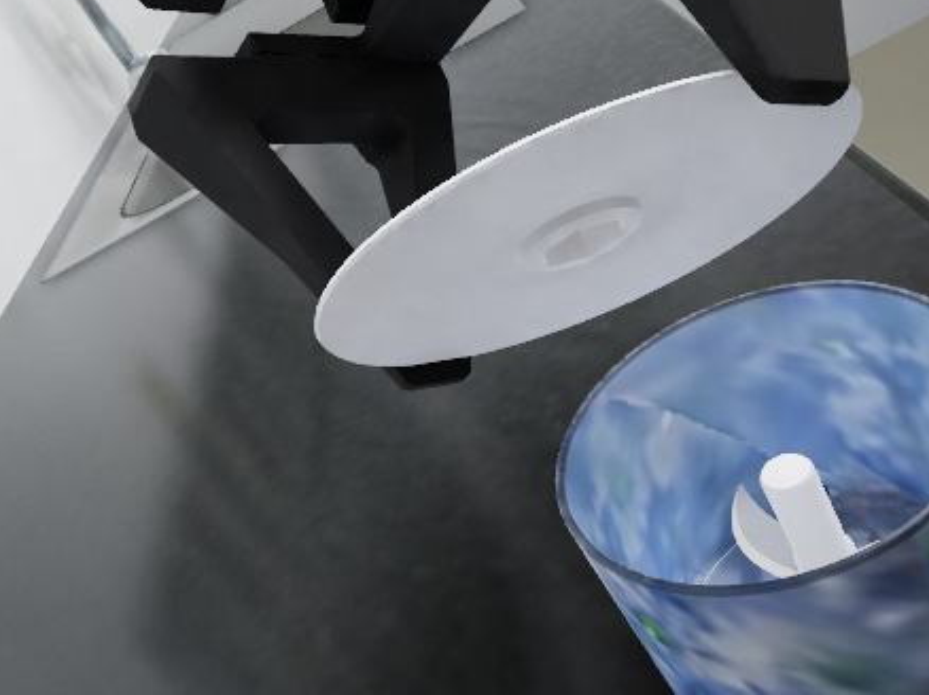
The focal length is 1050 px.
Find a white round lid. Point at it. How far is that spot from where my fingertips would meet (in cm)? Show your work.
Where the fingertips would meet: pixel (407, 419), depth ≈ 8.1 cm
White round lid: pixel (614, 168), depth ≈ 13.5 cm
Ahead = object depth - fingertip depth = 13.5 - 8.1 = 5.4 cm
Right of the fingertips ≈ 2.8 cm
Down from the fingertips ≈ -2.7 cm
Total distance = sqrt(ahead^2 + right^2 + down^2) = sqrt(5.4^2 + 2.8^2 + (-2.7)^2) = 6.7 cm
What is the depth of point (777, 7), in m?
0.120
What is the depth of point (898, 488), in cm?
26.3
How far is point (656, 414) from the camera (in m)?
0.257
